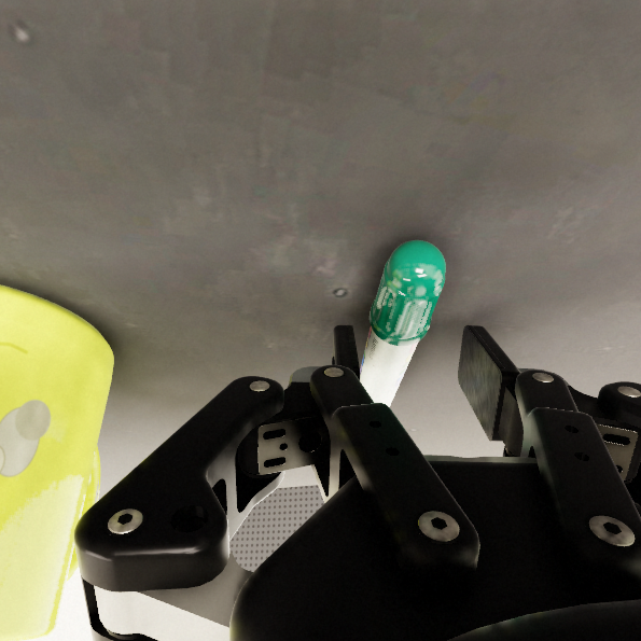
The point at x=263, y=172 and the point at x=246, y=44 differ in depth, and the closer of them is the point at x=246, y=44.
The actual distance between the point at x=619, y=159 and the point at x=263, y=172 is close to 8 centimeters.
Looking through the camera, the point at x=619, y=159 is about 11 centimeters away.
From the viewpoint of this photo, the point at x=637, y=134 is 10 centimeters away.
